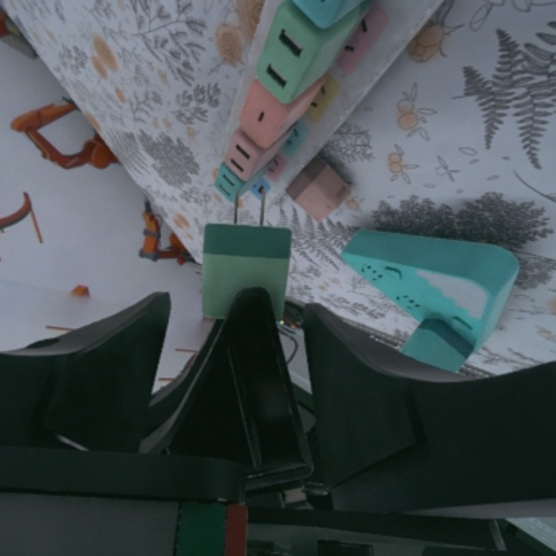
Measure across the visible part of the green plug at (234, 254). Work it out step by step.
True size: about 4.1 cm
Edge pixels: (202, 253), (290, 257)
Apparent size = sqrt((290 - 202)^2 + (257 - 253)^2) = 88 px
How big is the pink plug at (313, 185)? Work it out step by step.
True size: about 4.5 cm
Edge pixels: (299, 171), (336, 208)
Apparent size = sqrt((336 - 299)^2 + (208 - 171)^2) = 52 px
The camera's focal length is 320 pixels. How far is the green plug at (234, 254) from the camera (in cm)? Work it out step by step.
Depth = focal length * true size / apparent size = 320 * 4.1 / 88 = 14.9 cm
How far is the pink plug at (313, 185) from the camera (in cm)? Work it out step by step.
Depth = focal length * true size / apparent size = 320 * 4.5 / 52 = 27.7 cm
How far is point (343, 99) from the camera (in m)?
0.20
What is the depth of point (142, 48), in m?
0.34
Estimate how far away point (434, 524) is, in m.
0.07
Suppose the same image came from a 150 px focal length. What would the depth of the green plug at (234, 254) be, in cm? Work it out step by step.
Depth = focal length * true size / apparent size = 150 * 4.1 / 88 = 7.0 cm
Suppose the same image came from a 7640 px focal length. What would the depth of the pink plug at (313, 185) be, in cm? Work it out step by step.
Depth = focal length * true size / apparent size = 7640 * 4.5 / 52 = 661.2 cm
